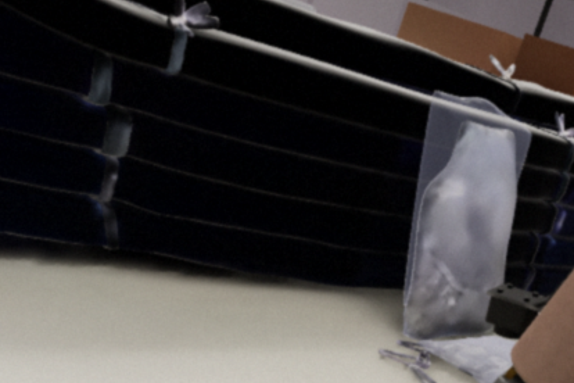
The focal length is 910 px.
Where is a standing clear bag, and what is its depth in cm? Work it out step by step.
Location: (455, 221)
Opposite edges: (444, 337), (484, 98)
Size in the image = √((484 − 444)² + (337 − 98)²) = 242 px
Actual size ≈ 25.0 cm
Depth = focal length × actual size / size in the image = 910 × 25.0 / 242 = 94.0 cm
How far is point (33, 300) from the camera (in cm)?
65.5
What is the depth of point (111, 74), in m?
0.702
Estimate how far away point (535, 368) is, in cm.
43.4
